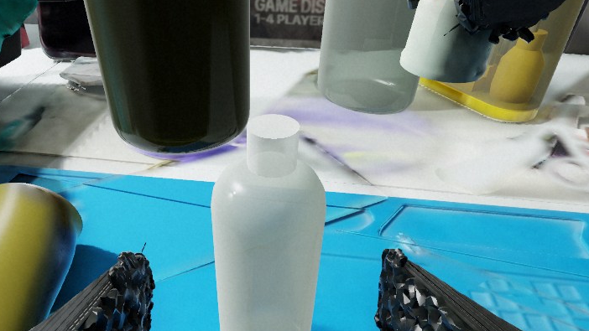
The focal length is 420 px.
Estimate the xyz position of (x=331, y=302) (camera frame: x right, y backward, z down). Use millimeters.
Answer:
(12, -144, 48)

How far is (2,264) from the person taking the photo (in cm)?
11.5

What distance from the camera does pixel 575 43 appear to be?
38.1 centimetres

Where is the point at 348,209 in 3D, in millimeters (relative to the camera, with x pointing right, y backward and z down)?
(22, -189, 21)

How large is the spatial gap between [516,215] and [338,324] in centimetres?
10.2

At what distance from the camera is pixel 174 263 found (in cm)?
15.3

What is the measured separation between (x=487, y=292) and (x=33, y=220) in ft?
0.517

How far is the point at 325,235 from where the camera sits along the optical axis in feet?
0.568

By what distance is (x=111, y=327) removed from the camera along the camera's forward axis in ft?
0.223

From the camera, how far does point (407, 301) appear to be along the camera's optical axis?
8.7 cm

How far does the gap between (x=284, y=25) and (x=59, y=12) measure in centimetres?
18.1

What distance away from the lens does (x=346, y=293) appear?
0.148 metres

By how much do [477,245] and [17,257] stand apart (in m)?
0.168

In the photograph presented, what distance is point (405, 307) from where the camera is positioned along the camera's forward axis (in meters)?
0.086
